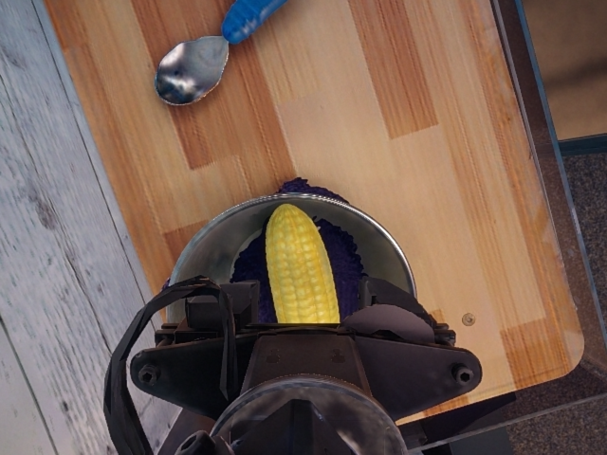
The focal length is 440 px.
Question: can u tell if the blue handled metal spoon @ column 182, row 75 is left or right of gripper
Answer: Left.

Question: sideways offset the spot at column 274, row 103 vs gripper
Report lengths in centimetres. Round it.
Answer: 2 cm left.

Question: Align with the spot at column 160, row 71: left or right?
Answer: Left.

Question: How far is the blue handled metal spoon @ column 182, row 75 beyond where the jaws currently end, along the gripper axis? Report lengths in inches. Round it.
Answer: 3 in.

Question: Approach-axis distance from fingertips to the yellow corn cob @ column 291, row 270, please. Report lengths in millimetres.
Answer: 27 mm.

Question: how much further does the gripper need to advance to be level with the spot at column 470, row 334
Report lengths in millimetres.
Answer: 76 mm.

